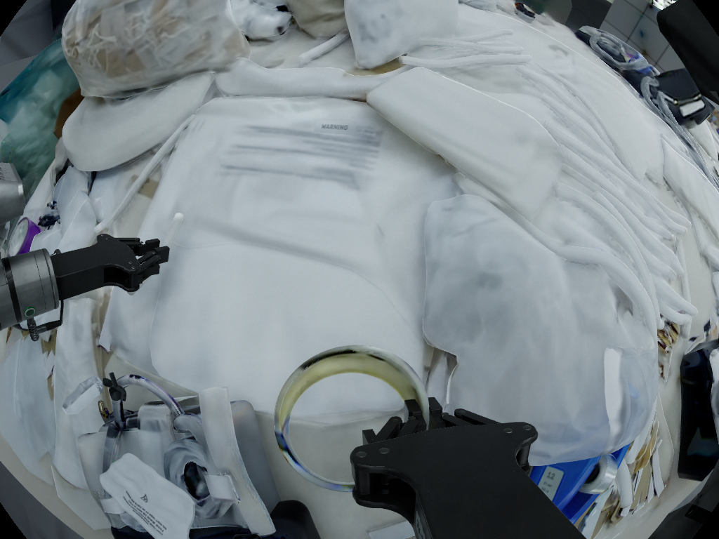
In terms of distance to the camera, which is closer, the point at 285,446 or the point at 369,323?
the point at 285,446

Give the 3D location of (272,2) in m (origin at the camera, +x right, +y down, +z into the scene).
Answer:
(-0.213, -0.657, 0.492)

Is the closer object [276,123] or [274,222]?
[274,222]

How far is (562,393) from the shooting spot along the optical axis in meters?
0.17

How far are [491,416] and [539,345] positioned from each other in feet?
0.23

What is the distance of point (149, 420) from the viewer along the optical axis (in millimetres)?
204

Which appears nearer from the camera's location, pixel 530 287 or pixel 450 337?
pixel 530 287

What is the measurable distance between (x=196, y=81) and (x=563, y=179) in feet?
2.02

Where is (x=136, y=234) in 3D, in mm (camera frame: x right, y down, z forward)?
(-316, -50, 334)

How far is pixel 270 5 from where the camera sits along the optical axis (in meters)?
0.50

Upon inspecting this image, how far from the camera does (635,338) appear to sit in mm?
211

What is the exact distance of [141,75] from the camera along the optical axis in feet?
1.08

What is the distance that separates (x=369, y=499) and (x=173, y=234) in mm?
334

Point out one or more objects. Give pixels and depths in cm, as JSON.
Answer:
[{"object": "white elongated sheet", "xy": [418, 95], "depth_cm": 35.0}]

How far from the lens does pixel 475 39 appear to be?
0.46 meters

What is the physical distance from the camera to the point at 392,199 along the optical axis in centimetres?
35.3

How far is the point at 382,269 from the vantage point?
0.32m

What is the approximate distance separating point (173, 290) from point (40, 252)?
0.17m
